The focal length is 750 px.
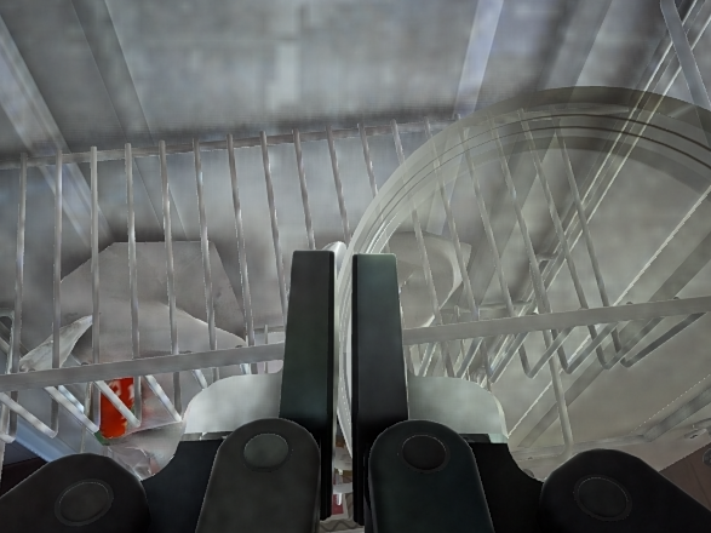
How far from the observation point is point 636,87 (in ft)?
1.000

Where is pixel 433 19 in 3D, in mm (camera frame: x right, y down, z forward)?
(28, -88, 266)

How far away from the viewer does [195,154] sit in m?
0.295

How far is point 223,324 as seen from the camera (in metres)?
0.398

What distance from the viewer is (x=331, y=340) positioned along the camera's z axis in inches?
3.95

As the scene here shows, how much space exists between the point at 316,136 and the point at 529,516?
0.777ft

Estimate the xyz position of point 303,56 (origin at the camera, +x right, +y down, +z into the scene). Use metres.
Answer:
(-0.019, -0.077, 0.273)

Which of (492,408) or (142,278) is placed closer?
(492,408)

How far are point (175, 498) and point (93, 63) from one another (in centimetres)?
22.4

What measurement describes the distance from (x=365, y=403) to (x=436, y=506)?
0.018 m

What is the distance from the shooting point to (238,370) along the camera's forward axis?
33.8cm

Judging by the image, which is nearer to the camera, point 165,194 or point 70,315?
point 165,194

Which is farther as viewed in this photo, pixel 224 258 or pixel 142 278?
pixel 224 258

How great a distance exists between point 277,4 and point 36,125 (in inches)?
4.35

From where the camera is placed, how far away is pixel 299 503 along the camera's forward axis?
77 millimetres

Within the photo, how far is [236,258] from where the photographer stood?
40.2 cm

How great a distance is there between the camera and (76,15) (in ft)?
0.817

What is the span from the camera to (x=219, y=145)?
11.82 inches

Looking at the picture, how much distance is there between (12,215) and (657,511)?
31.9 cm

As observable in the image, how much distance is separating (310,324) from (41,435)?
72.6cm

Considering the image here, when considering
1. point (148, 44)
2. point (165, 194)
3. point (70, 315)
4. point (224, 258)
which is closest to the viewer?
point (148, 44)

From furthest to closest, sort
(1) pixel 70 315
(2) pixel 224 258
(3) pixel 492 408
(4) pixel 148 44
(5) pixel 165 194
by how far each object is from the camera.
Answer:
(2) pixel 224 258 > (1) pixel 70 315 > (5) pixel 165 194 > (4) pixel 148 44 > (3) pixel 492 408

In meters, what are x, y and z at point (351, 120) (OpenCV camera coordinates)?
(-0.002, -0.061, 0.310)
